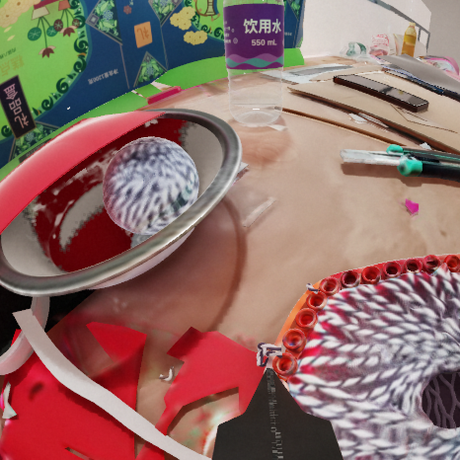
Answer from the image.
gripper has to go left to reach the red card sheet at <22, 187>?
Yep.
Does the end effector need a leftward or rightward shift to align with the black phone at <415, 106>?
Right.
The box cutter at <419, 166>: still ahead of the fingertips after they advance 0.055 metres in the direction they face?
Yep.
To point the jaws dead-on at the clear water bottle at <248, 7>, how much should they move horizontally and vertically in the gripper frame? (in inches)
0.5 inches left, 9.5 inches up.
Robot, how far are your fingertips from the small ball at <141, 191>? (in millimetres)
90 millimetres.
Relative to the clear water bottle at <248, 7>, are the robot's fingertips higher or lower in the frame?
Lower.
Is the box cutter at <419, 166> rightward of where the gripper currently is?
Yep.
